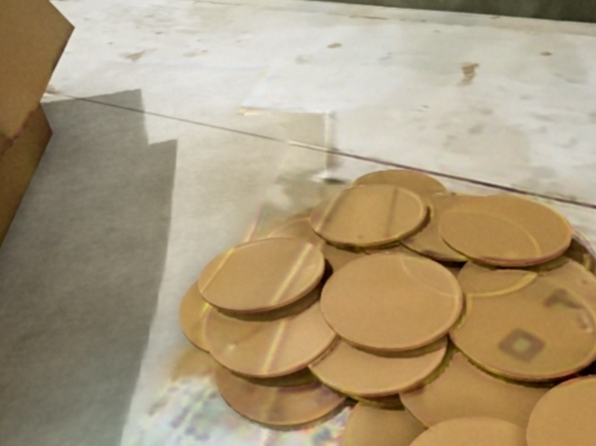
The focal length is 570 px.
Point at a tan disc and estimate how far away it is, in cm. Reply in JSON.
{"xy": [404, 283], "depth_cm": 23.7}
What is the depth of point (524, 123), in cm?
34.3
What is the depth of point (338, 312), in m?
0.23
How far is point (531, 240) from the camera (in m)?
0.25
